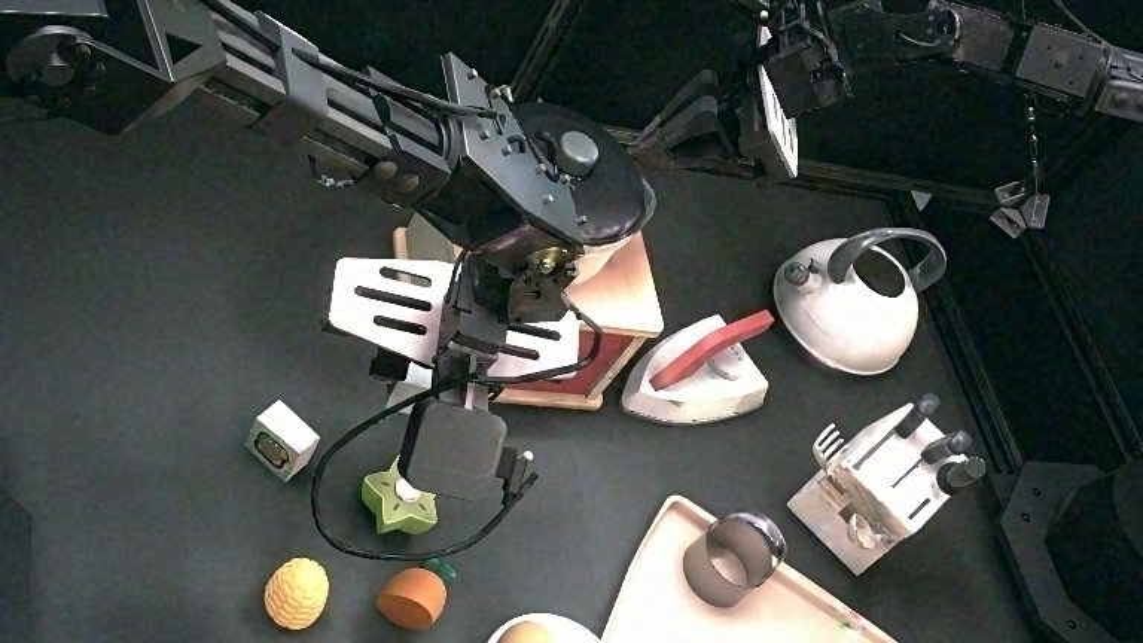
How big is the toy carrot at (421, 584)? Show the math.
True size ≈ 4.5 cm
Edge pixels: (396, 623), (438, 561)
Size in the image = √((438 - 396)² + (623 - 561)²) = 75 px
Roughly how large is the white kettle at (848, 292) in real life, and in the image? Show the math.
True size ≈ 13.3 cm
Edge pixels: (813, 365), (881, 227)
Size in the image = √((881 - 813)² + (365 - 227)²) = 154 px
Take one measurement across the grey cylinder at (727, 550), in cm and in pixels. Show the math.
True size ≈ 5.4 cm
Edge pixels: (707, 528), (760, 586)
Size in the image = √((760 - 707)² + (586 - 528)²) = 79 px
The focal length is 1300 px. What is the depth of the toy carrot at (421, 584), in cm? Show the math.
Distance = focal length · true size / size in the image = 1300 · 4.5 / 75 = 78.0 cm
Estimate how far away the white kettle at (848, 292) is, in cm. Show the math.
Distance = focal length · true size / size in the image = 1300 · 13.3 / 154 = 112.3 cm
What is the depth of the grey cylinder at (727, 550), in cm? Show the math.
Distance = focal length · true size / size in the image = 1300 · 5.4 / 79 = 88.9 cm
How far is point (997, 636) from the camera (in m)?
1.019
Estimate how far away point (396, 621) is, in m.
0.806
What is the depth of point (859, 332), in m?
1.080
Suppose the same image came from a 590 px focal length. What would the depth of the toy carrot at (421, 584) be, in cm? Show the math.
Distance = focal length · true size / size in the image = 590 · 4.5 / 75 = 35.4 cm
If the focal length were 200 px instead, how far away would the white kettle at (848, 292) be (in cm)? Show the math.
Distance = focal length · true size / size in the image = 200 · 13.3 / 154 = 17.3 cm
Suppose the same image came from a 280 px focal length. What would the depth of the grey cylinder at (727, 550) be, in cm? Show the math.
Distance = focal length · true size / size in the image = 280 · 5.4 / 79 = 19.1 cm
